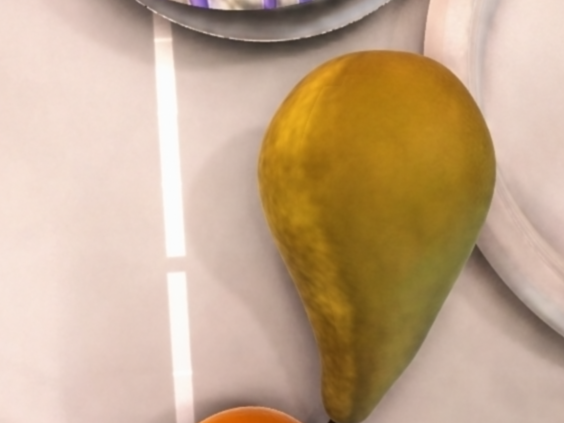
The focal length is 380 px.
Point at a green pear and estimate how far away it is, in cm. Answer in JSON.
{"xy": [366, 172], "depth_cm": 8.0}
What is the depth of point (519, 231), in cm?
12.5
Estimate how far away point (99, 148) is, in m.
0.14
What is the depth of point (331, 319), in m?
0.11
